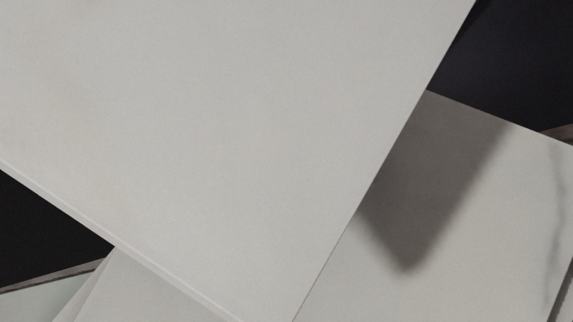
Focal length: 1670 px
[INFO] the surface at <42, 87> distance to camera: 0.473 metres
[INFO] distance the surface at <272, 233> to the surface at <116, 133>: 0.055 metres
[INFO] the surface at <157, 142> to the surface at <42, 87> straight line: 0.037 metres
[INFO] the surface at <266, 253> z-depth: 0.491 metres
[INFO] the surface at <308, 27> depth value: 0.507 metres
[INFO] the surface at <308, 27> distance from the surface at <266, 253>: 0.071 metres
[INFO] distance from camera to the surface at <272, 233>: 0.493 metres
[INFO] the surface at <116, 133> depth (from camera): 0.479 metres
